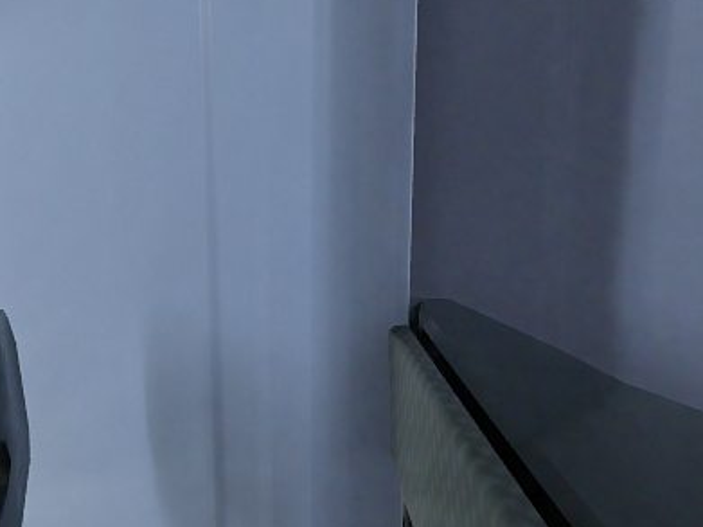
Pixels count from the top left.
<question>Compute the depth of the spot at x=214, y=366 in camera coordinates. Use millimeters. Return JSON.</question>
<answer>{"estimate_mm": 81}</answer>
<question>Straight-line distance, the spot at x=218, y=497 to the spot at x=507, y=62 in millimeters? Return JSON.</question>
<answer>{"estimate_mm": 42}</answer>
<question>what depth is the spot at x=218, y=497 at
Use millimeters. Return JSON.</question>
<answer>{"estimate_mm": 85}</answer>
